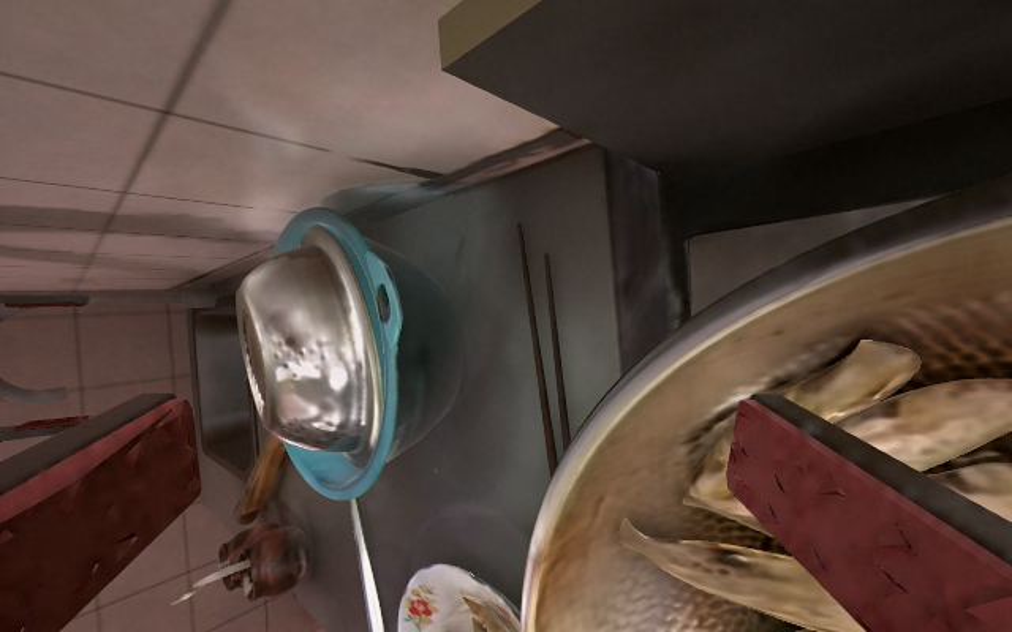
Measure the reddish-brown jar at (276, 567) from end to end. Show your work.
Actual span ≈ 8.1 cm
Endpoints: (260, 536), (288, 590)
Span in pixels = √((288 − 260)² + (590 − 536)²) = 61 px
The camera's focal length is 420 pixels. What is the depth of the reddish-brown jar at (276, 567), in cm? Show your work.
Depth = focal length × actual span ÷ span in pixels = 420 × 8.1 ÷ 61 = 55.8 cm
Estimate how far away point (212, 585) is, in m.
1.066
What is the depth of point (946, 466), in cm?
15.6
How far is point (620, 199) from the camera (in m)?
0.272
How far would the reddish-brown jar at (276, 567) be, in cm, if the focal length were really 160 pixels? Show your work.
Depth = focal length × actual span ÷ span in pixels = 160 × 8.1 ÷ 61 = 21.2 cm
